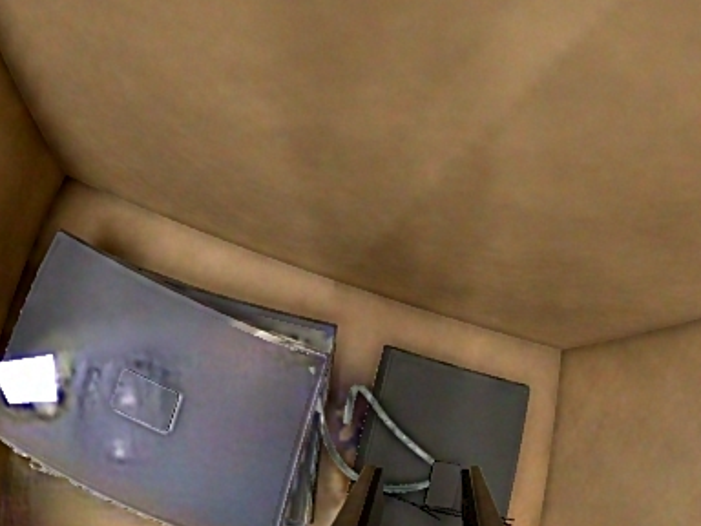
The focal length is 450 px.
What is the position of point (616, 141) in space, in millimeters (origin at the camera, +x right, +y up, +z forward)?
(104, 47, 150)

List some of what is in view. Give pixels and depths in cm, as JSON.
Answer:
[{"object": "grey slab", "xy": [163, 388], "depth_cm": 28.7}]

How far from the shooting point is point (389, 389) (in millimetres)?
389

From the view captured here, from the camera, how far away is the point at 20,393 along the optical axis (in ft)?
0.839

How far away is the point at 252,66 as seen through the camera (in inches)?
6.93

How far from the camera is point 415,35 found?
13.7cm

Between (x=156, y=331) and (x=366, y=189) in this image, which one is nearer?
(x=366, y=189)

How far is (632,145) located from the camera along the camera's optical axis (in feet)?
0.487

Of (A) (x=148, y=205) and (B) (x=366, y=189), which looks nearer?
(B) (x=366, y=189)

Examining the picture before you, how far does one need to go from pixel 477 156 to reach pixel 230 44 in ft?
0.386

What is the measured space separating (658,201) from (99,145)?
359 mm

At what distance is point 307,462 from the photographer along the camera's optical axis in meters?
0.313

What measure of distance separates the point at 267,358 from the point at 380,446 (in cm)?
13.5

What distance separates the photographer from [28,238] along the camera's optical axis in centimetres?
33.8

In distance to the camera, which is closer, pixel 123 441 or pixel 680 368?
pixel 123 441

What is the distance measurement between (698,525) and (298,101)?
1.272 feet

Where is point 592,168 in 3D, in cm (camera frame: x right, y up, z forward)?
(10.4, 4.0, 17.1)

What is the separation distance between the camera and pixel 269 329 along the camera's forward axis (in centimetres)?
32.9
